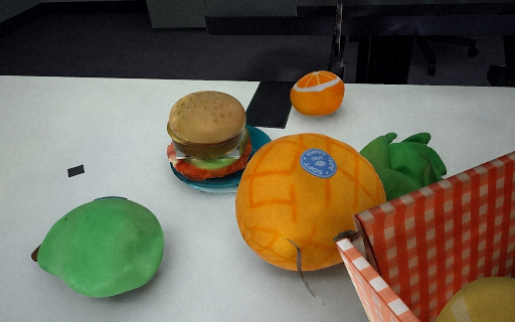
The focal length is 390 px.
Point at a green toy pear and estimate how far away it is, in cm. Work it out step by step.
Location: (127, 260)
Endpoints: (73, 290), (138, 203)
Span in pixels = √((138 - 73)² + (290 - 203)²) = 109 px
Physical span ≈ 6.3 cm
Depth = focal length · physical span / span in pixels = 390 · 6.3 / 109 = 22.5 cm
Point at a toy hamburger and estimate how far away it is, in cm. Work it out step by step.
Location: (224, 144)
Endpoints: (198, 91), (214, 176)
Span in pixels = √((214 - 198)² + (176 - 91)²) = 86 px
Physical span ≈ 7.5 cm
Depth = focal length · physical span / span in pixels = 390 · 7.5 / 86 = 34.0 cm
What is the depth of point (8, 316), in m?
0.257
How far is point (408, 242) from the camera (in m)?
0.176
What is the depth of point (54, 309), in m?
0.259
